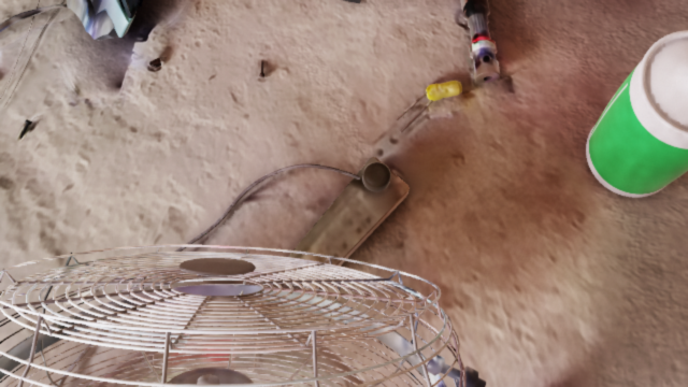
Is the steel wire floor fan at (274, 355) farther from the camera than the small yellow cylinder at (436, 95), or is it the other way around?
the small yellow cylinder
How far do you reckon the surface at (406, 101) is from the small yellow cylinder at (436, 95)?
42 millimetres
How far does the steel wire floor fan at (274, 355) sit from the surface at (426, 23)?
527 millimetres
